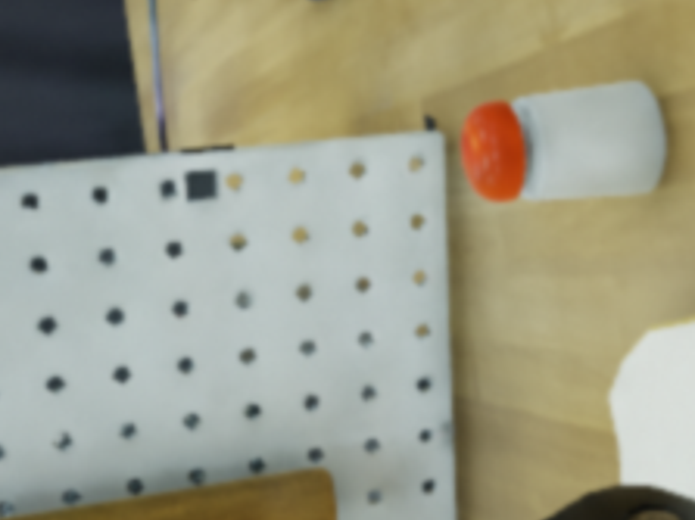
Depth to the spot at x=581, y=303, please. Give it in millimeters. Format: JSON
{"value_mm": 484}
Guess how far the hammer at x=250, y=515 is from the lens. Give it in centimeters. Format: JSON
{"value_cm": 58.3}
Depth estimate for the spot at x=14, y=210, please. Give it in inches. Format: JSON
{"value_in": 22.0}
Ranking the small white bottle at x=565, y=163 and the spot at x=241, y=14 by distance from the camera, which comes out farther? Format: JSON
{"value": "spot at x=241, y=14"}
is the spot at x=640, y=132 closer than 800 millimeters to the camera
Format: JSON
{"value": true}
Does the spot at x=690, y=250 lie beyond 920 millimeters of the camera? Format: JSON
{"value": false}
